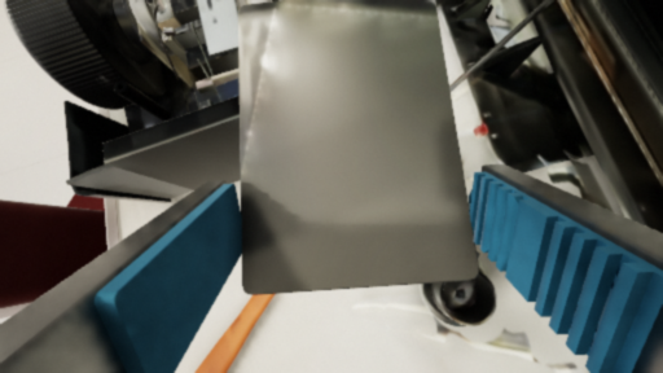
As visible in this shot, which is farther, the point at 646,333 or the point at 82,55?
the point at 82,55

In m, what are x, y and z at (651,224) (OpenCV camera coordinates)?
(0.174, 0.021, 0.146)

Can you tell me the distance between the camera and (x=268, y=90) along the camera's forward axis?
9.1cm

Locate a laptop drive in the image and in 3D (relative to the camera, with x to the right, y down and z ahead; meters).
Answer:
[333, 84], at (0.001, -0.034, 0.090)

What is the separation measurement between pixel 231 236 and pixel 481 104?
0.747 feet

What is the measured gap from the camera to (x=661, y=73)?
0.462 feet

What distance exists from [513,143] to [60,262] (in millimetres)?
578

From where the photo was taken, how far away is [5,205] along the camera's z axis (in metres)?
0.345

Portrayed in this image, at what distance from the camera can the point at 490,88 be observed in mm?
225

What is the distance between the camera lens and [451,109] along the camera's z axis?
0.086 meters

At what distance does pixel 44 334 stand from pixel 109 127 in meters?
0.242

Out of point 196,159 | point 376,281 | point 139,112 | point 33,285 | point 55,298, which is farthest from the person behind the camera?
point 33,285

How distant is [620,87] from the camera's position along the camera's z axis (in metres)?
0.151

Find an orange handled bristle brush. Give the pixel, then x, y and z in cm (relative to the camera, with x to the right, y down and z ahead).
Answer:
(242, 324), at (-6.7, 10.4, 20.2)

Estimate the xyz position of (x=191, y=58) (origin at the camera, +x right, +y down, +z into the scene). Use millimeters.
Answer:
(-107, -97, 205)

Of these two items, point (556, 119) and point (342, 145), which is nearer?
point (342, 145)

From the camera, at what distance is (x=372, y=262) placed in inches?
3.13

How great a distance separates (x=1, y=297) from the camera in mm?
313

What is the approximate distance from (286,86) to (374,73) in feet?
0.098
